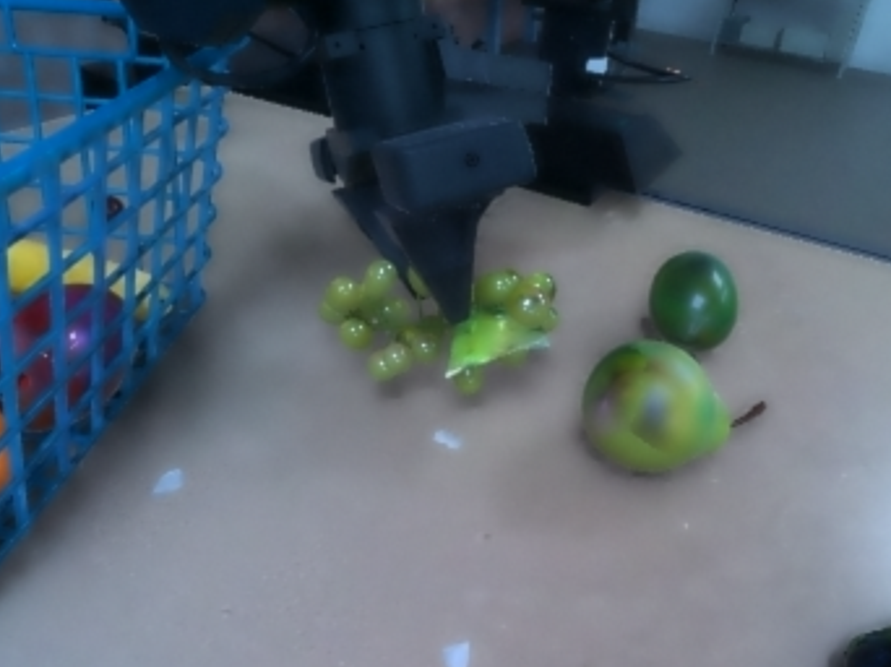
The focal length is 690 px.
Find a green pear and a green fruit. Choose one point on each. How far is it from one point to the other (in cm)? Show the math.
Green pear: at (647, 392), depth ≈ 33.0 cm
Green fruit: at (699, 285), depth ≈ 43.0 cm
Offset in the image plane ≈ 8.0 cm
Depth offset = 43.0 − 33.0 = 10.0 cm
Straight-line distance = √(offset in the image plane² + depth offset²) = √(8.0² + 10.0²) = 12.8 cm
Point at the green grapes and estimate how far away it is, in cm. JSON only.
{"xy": [501, 329], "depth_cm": 36.7}
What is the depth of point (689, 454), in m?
0.340
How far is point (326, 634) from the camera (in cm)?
28.0
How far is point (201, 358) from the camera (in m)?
0.418
